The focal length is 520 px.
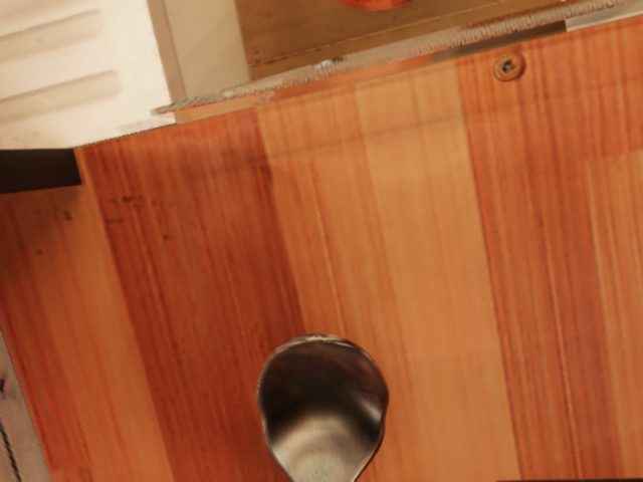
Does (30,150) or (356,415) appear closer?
(356,415)

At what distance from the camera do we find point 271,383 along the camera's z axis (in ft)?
0.402

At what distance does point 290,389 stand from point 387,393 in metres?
0.023

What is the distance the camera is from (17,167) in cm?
14.6

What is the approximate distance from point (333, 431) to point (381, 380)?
20 mm

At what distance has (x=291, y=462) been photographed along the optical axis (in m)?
0.129

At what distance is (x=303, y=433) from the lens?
0.424 ft

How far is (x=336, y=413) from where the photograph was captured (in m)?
0.129

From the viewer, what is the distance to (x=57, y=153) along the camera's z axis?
0.532ft

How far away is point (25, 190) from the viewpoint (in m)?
0.148

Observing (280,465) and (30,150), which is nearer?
(280,465)

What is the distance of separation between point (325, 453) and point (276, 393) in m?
0.021

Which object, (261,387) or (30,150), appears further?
(30,150)

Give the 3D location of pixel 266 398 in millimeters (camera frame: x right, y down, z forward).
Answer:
(-13, 38, 124)

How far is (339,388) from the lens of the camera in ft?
0.415

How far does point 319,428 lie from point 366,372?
21 mm

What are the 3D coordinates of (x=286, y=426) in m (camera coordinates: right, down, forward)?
(-0.009, 0.046, 0.128)
